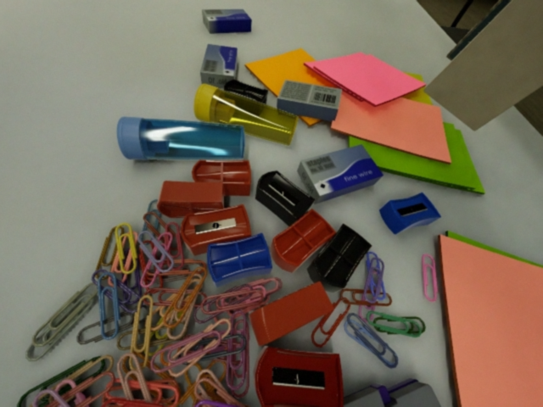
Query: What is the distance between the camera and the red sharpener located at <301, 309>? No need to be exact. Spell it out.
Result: ten centimetres
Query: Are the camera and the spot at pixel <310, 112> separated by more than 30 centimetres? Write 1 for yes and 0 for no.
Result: 0
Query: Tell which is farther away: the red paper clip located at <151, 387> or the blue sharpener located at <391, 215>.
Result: the blue sharpener
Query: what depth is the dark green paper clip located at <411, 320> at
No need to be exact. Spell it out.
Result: twelve centimetres
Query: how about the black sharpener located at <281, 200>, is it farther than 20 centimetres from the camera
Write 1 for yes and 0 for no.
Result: 0
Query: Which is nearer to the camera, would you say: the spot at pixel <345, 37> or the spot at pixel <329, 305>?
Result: the spot at pixel <329, 305>
